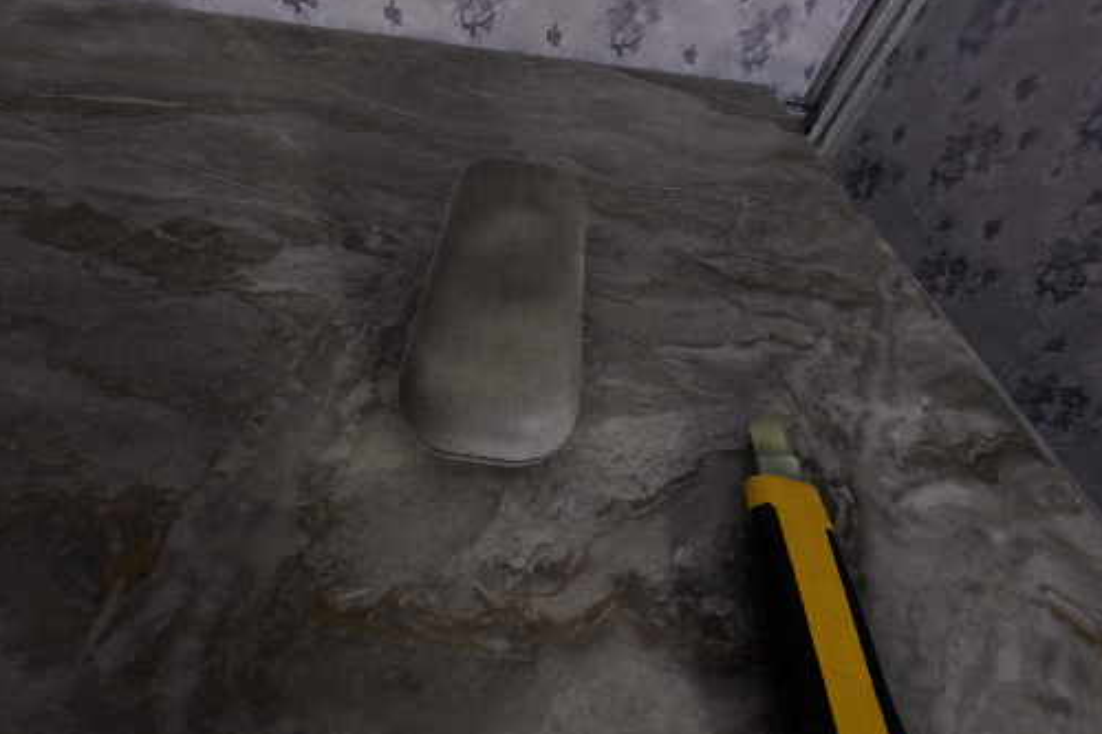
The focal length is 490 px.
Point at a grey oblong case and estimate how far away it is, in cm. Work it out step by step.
Location: (514, 351)
Edges: (421, 297), (581, 324)
Apparent size = √((581 − 421)² + (324 − 297)²) = 162 px
Actual size ≈ 6.0 cm
Depth = focal length × actual size / apparent size = 490 × 6.0 / 162 = 18.1 cm
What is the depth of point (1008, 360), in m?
0.337
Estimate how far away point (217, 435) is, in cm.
17.0
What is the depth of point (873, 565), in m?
0.191
